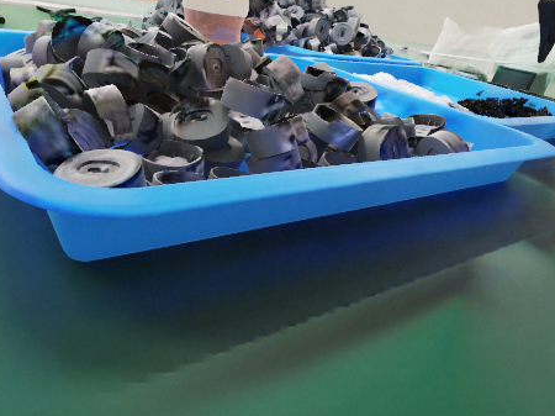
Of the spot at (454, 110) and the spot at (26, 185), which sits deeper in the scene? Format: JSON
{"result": "spot at (454, 110)"}

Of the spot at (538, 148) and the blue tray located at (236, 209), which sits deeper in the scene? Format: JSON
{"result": "spot at (538, 148)"}

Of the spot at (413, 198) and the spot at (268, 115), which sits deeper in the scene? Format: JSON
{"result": "spot at (413, 198)"}

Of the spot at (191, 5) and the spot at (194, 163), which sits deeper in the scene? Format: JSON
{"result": "spot at (191, 5)"}

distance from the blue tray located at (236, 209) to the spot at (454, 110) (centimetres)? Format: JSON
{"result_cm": 25.2}

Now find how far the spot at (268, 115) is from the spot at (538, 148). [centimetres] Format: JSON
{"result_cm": 18.4}

